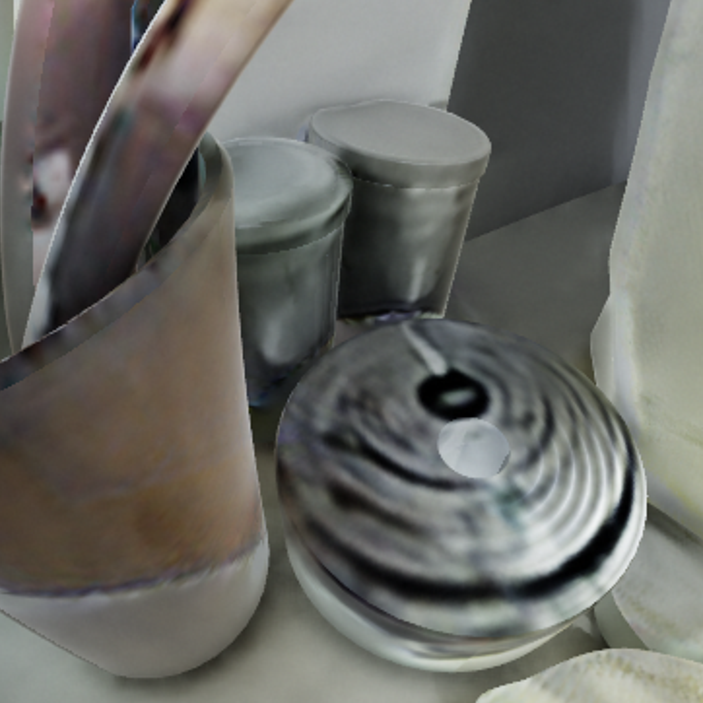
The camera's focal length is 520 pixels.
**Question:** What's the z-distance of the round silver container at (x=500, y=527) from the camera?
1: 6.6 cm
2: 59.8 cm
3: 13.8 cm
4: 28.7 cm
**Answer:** 3: 13.8 cm

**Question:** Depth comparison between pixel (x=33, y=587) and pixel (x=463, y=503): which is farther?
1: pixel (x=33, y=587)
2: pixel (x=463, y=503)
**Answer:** 2: pixel (x=463, y=503)

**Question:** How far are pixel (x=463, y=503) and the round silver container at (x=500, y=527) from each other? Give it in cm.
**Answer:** 1.3 cm

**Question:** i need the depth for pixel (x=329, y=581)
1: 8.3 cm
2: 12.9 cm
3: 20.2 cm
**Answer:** 2: 12.9 cm

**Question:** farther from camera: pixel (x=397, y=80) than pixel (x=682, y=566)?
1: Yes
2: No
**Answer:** 1: Yes

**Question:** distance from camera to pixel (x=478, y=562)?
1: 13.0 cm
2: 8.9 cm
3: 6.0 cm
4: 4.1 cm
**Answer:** 1: 13.0 cm

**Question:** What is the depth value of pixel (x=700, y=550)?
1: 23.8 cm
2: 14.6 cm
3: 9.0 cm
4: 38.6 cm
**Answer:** 2: 14.6 cm

